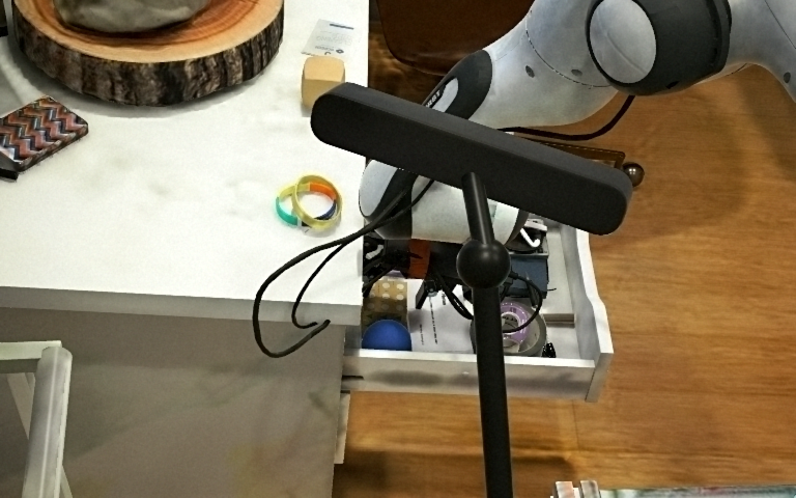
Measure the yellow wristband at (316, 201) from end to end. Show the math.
Real size ≈ 5.9 cm
Edge pixels: (293, 190), (340, 213)
Size in the image = √((340 - 293)² + (213 - 190)²) = 52 px
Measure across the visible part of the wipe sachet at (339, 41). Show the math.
Real size ≈ 6.7 cm
Edge pixels: (310, 35), (357, 46)
Size in the image = √((357 - 310)² + (46 - 35)²) = 48 px
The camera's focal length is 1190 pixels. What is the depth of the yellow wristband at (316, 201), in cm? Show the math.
Distance = focal length × real size / size in the image = 1190 × 5.9 / 52 = 135.0 cm
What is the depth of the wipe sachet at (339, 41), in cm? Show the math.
Distance = focal length × real size / size in the image = 1190 × 6.7 / 48 = 166.1 cm
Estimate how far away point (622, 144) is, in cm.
267.3
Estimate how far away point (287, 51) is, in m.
1.570
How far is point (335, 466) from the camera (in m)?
2.013
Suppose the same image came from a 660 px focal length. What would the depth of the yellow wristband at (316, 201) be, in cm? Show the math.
Distance = focal length × real size / size in the image = 660 × 5.9 / 52 = 74.9 cm
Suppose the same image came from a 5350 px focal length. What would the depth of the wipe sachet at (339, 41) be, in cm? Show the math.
Distance = focal length × real size / size in the image = 5350 × 6.7 / 48 = 746.8 cm
